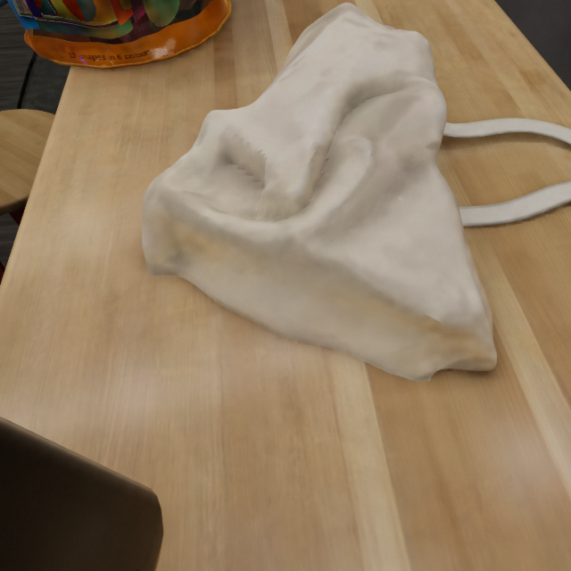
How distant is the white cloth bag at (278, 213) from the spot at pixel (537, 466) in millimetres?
240 mm
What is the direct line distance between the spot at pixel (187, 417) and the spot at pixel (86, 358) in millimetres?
94 mm
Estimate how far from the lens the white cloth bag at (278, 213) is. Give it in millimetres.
331 mm
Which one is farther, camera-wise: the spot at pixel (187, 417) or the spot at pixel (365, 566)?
The spot at pixel (187, 417)
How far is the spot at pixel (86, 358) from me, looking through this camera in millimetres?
334 mm
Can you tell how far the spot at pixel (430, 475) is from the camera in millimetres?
281 mm
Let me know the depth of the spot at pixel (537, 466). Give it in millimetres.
282 mm
